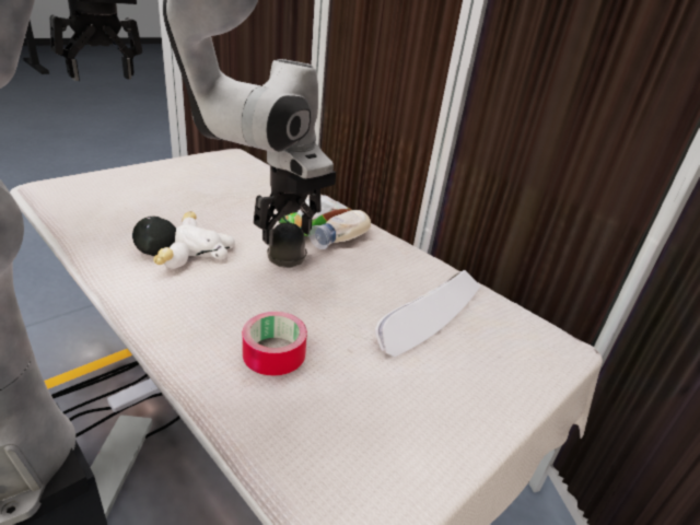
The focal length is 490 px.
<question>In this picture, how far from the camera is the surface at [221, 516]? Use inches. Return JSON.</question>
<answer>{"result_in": 50.3}</answer>
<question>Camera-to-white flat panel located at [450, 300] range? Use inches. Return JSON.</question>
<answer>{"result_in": 36.3}</answer>
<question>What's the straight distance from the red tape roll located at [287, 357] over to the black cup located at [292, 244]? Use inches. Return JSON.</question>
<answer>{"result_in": 11.8}</answer>
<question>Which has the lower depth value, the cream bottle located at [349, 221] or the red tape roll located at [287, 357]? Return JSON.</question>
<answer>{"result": "red tape roll"}</answer>
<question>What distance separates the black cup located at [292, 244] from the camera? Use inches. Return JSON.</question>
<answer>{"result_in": 38.1}</answer>
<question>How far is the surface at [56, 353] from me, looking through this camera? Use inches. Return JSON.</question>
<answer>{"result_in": 67.0}</answer>
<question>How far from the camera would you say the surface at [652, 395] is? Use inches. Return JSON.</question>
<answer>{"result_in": 40.6}</answer>
